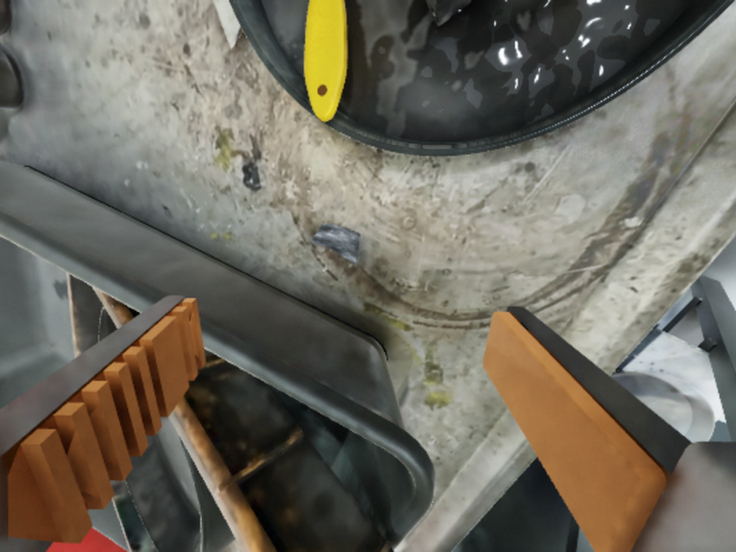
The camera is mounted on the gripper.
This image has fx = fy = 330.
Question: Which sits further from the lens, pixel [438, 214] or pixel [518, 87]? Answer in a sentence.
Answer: Depth comparison of pixel [518, 87] and pixel [438, 214]: the farther is pixel [438, 214].

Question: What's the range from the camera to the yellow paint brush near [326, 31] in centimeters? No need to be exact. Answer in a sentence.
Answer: The distance between the lens and the yellow paint brush near [326, 31] is 18cm.

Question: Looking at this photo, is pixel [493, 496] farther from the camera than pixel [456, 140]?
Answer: Yes

